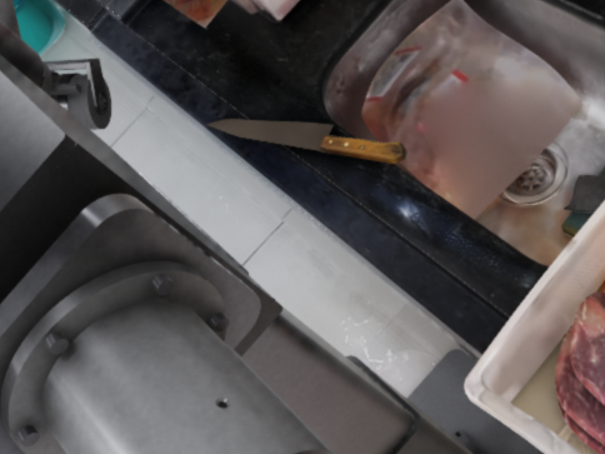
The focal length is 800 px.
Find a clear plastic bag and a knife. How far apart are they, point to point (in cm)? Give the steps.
Clear plastic bag: at (484, 121), depth ~ 122.6 cm
Knife: at (291, 131), depth ~ 117.9 cm
Gap across the image ~ 29.4 cm
Depth gap = 122.6 - 117.9 = 4.7 cm
Total distance = sqrt(gap across the image**2 + depth gap**2) = sqrt(29.4**2 + 4.7**2) = 29.8 cm
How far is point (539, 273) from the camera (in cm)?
96.5
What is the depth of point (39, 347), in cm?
39.8
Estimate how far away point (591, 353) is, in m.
0.828
